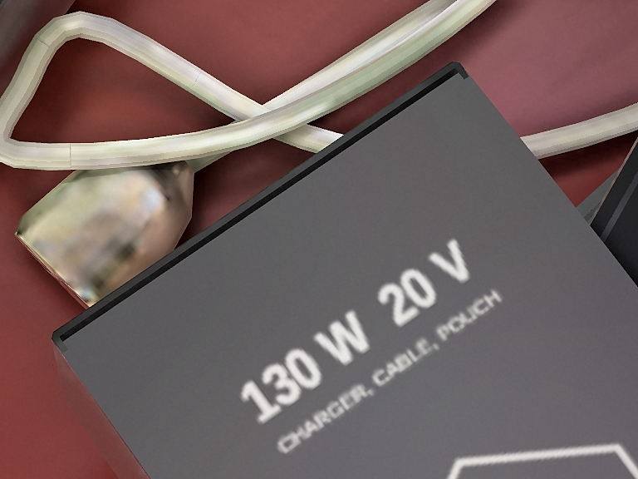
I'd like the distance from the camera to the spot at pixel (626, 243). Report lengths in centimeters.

45.9 centimetres.

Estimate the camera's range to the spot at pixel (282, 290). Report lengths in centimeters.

44.9 centimetres.

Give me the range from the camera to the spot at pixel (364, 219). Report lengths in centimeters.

45.4 centimetres.

